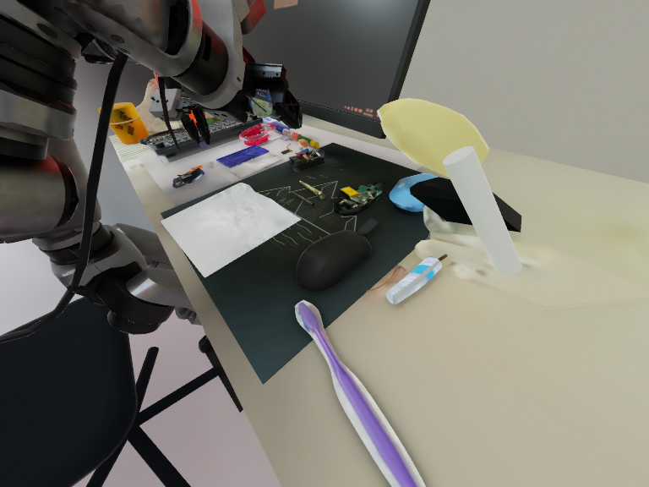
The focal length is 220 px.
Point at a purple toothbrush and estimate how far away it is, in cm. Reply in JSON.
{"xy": [353, 398], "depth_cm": 19.2}
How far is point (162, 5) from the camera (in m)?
0.13
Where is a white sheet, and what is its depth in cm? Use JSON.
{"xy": [239, 219], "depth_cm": 40.5}
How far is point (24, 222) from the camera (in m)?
0.15
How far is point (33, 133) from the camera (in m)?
0.13
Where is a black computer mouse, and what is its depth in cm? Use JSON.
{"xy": [330, 253], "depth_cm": 27.8}
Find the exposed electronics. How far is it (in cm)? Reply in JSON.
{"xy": [343, 207], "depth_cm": 40.5}
